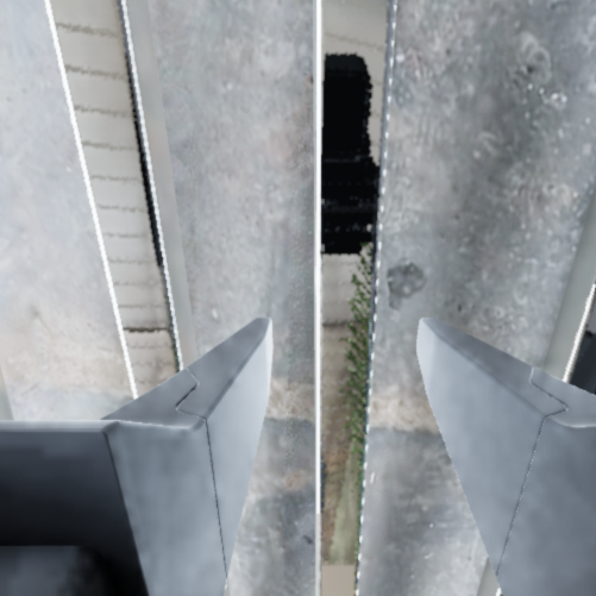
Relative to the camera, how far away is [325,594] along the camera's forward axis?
205 millimetres

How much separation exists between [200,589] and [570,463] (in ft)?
0.184

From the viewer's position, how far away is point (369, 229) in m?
0.126

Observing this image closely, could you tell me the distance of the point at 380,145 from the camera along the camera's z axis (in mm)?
115

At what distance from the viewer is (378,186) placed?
0.120m

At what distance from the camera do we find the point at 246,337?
0.304 ft

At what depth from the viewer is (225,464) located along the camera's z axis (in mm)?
70

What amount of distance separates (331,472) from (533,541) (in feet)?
0.379

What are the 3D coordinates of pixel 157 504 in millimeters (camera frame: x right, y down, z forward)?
(-16, 23, 47)

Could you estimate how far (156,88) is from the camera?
127 millimetres

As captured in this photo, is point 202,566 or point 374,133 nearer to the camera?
point 202,566

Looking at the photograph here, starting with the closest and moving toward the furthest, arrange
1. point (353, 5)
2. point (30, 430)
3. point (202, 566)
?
point (30, 430) < point (202, 566) < point (353, 5)

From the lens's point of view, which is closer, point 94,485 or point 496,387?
point 94,485

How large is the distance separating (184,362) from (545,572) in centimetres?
12.8

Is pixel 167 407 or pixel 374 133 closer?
pixel 167 407

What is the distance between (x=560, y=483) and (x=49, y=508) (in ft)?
0.206

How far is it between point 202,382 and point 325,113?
82 mm

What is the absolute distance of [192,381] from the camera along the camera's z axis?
0.071 m

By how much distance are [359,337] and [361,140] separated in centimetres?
6.5

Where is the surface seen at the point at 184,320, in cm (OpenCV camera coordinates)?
(-4.3, 0.8, 15.7)

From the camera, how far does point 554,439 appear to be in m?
0.056

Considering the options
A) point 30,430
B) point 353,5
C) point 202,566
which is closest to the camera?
point 30,430

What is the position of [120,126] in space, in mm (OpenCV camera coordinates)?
(-51, -50, 118)
